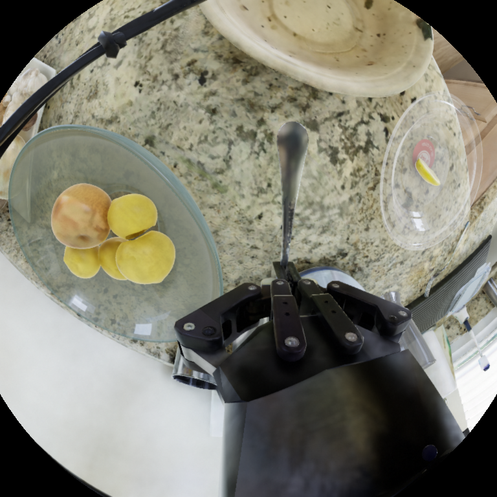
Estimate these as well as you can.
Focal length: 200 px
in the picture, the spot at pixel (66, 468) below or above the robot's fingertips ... below
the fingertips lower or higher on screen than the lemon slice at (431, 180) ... lower
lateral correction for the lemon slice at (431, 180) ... right
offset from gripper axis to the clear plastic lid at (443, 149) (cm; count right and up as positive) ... (+25.1, +15.7)
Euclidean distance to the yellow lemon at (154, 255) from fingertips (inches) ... 5.3
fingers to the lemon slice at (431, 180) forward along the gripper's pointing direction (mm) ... 34
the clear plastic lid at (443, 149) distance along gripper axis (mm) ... 38
